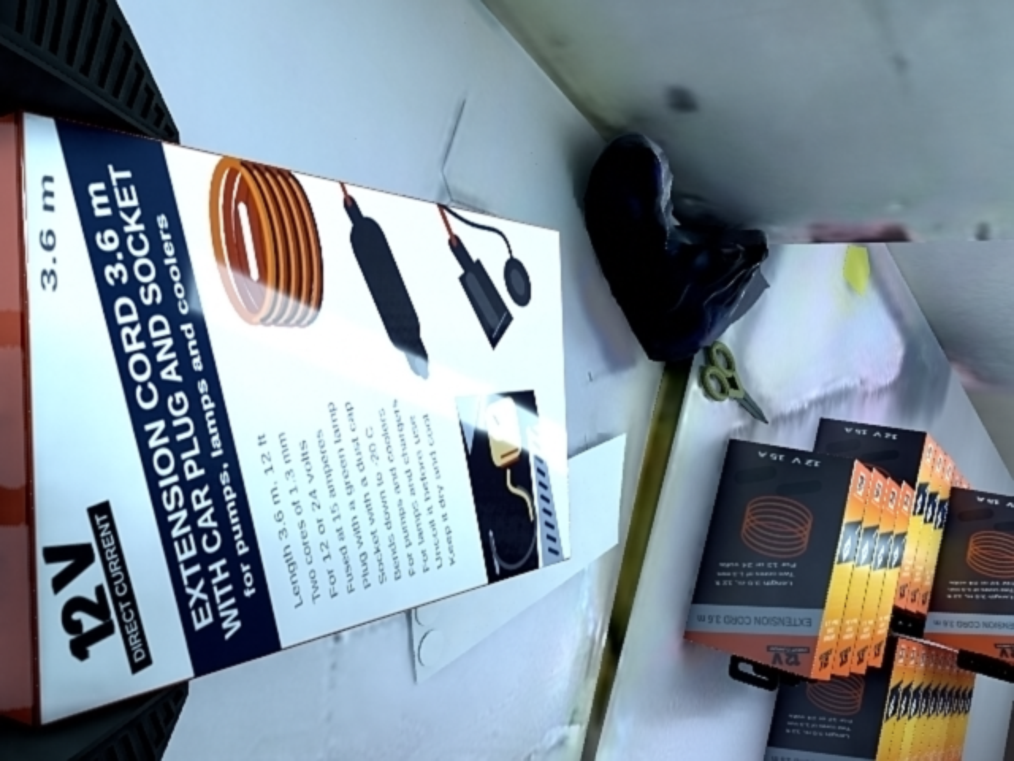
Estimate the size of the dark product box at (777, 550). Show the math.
Real span ≈ 18.3 cm
Edge pixels: (751, 684), (798, 450)
Span in the image = √((798 − 751)² + (684 − 450)²) = 239 px
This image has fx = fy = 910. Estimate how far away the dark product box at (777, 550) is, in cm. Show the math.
Depth = focal length × real span ÷ span in the image = 910 × 18.3 ÷ 239 = 69.7 cm
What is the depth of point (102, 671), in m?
0.156
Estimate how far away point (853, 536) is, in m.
0.696
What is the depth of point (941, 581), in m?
0.952
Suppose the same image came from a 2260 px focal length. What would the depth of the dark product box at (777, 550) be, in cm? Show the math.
Depth = focal length × real span ÷ span in the image = 2260 × 18.3 ÷ 239 = 173.0 cm
